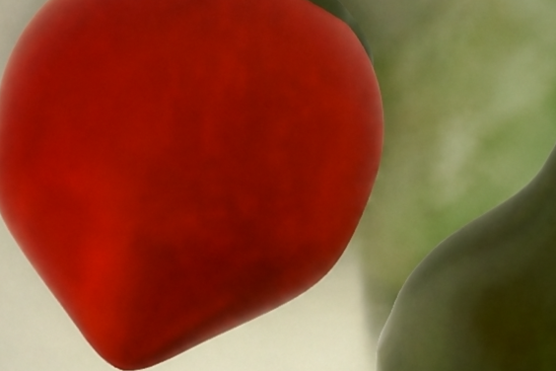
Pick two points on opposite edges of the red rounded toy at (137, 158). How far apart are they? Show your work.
Actual size: about 4.5 cm
Opposite edges: (5, 225), (369, 43)
Size in the image = sqrt((369 - 5)^2 + (225 - 43)^2) = 407 px
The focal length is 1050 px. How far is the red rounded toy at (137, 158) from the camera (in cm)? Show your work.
Distance = focal length * actual size / size in the image = 1050 * 4.5 / 407 = 11.6 cm
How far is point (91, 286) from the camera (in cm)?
11.1
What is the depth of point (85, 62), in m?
0.107
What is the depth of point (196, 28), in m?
0.109
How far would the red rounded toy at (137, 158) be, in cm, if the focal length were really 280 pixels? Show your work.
Distance = focal length * actual size / size in the image = 280 * 4.5 / 407 = 3.1 cm
